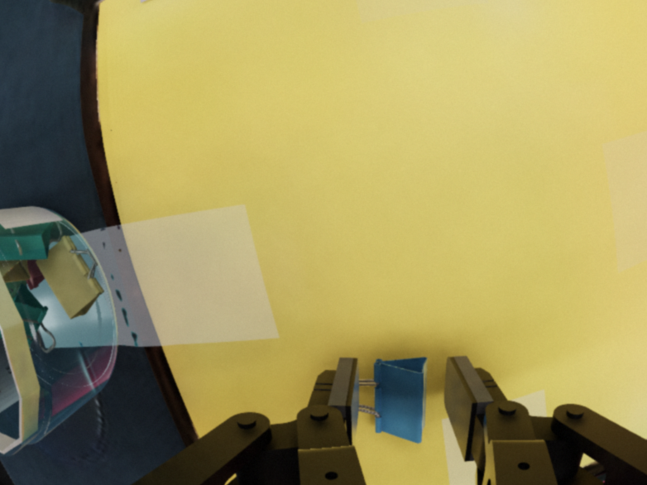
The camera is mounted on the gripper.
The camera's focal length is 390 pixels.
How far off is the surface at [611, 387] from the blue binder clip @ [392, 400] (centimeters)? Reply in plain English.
The 3D distance between the blue binder clip @ [392, 400] and the surface at [611, 387] comes to 10.5 centimeters.
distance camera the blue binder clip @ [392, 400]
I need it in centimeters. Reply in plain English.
Along the camera's viewing axis, the blue binder clip @ [392, 400] is 13.8 centimeters out.
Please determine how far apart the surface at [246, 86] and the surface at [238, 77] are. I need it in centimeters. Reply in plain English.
The surface at [246, 86] and the surface at [238, 77] sit about 0.5 centimeters from each other.
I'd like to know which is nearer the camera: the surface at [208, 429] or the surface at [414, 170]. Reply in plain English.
Of the surface at [208, 429] and the surface at [414, 170], the one in front from the camera's view is the surface at [414, 170].
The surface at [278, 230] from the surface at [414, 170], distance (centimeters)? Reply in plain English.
Measured point to point, the surface at [278, 230] and the surface at [414, 170] are 5.4 centimeters apart.
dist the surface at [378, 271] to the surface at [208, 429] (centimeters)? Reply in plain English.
The distance separating the surface at [378, 271] and the surface at [208, 429] is roughly 10.7 centimeters.
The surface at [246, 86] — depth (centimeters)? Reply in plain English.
Seen from the camera, the surface at [246, 86] lies at a depth of 13.7 centimeters.
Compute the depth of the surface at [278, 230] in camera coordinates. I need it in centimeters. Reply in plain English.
The camera depth at the surface at [278, 230] is 14.3 centimeters.
